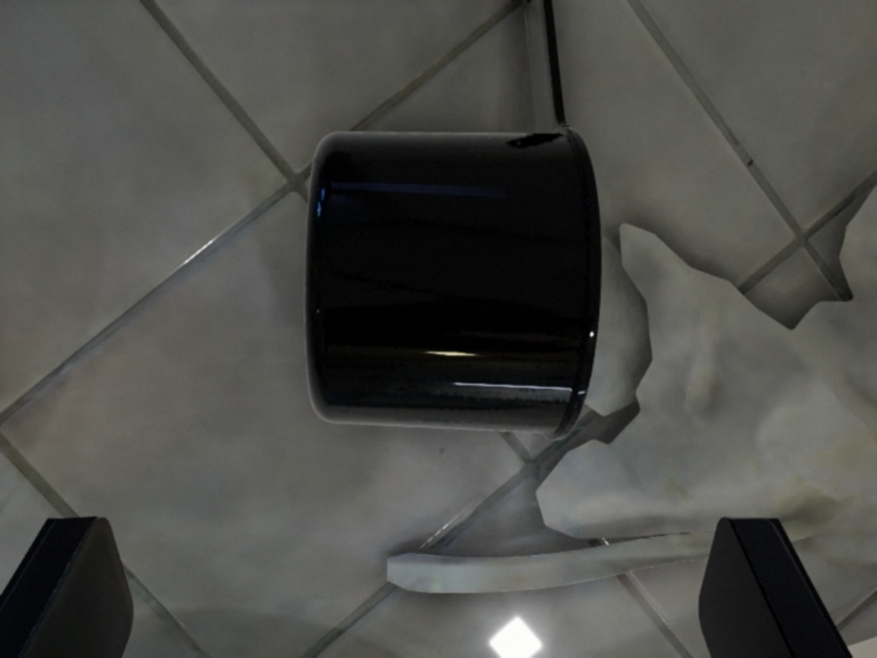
Question: Hey, is the hand aimed at pixel (x=168, y=320) to within about 1 inch? Write 1 for yes and 0 for no.
Answer: 0

Question: Hey, is the hand aimed at pixel (x=185, y=319) to within about 1 inch? Write 1 for yes and 0 for no.
Answer: 0

Question: What move in the plane perpendicular to the gripper's axis makes the tool tip face pixel (x=70, y=5) head-on? No need to be exact.
Answer: Left by 4 inches, then up by 2 inches.

Question: Is the small black pot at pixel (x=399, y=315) within a radius of 0.97 inches around the gripper fingertips? Write 1 for yes and 0 for no.
Answer: 0

Question: Let me know the depth of pixel (x=168, y=320). No need to be exact.
Answer: Approximately 9 inches.

